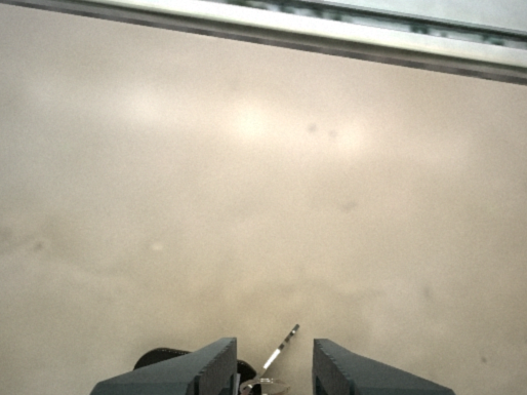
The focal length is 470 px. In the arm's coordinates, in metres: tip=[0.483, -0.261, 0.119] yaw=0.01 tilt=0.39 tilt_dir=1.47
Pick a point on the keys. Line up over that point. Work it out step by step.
Keys: pixel (246, 377)
Spot straight below the gripper: (272, 350)
Offset right in the picture ≈ -0.010 m
Offset up in the picture ≈ -0.009 m
Picture right, in the arm's axes = (cos(yaw), sin(yaw)) = (cos(0.01), sin(0.01)) = (1.000, 0.010)
Picture up, in the arm's axes = (-sin(yaw), cos(yaw)) = (-0.010, 1.000)
Move = offset right · picture right + offset up · picture up = -0.010 · (1.000, 0.010) + (-0.009) · (-0.010, 1.000) = (-0.010, -0.009) m
Target = tip + move = (0.483, -0.261) + (-0.010, -0.009) = (0.473, -0.270) m
Distance to move = √((-0.010)² + (-0.009)²) = 0.013 m
Already lined up (within 0.02 m)? 0.013 < 0.02, so yes
